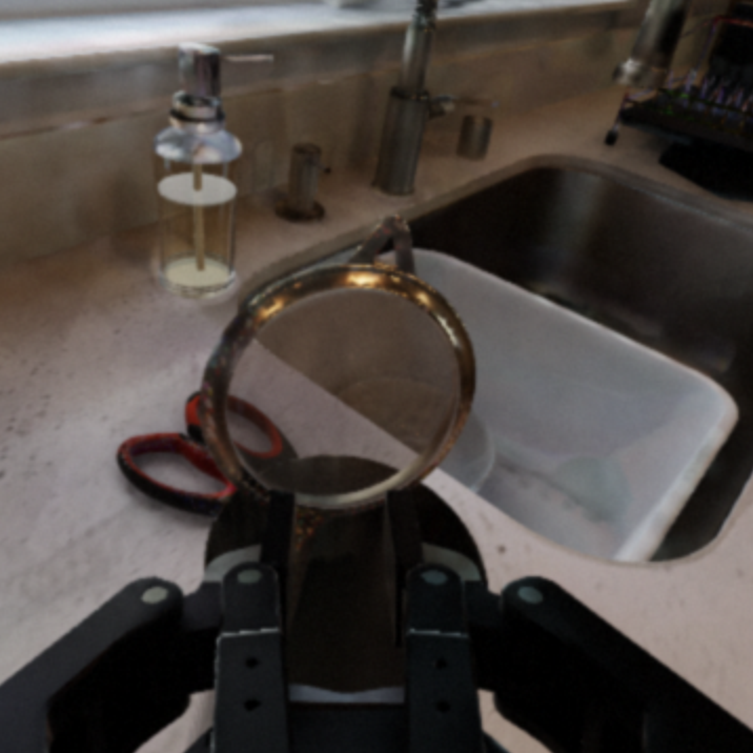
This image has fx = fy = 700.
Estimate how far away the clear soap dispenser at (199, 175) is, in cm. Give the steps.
True size ~ 18.9 cm
Opposite edges: (179, 296), (220, 54)
Size in pixels = sqrt((220 - 179)**2 + (296 - 54)**2) = 245 px
Distance = focal length * true size / size in pixels = 700 * 18.9 / 245 = 54.0 cm
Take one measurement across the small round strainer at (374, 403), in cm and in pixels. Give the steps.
True size ~ 7.7 cm
Opposite edges: (235, 485), (473, 346)
Size in pixels = sqrt((473 - 235)**2 + (485 - 346)**2) = 276 px
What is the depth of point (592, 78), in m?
1.309
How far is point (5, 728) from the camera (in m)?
0.109
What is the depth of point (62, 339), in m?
0.505
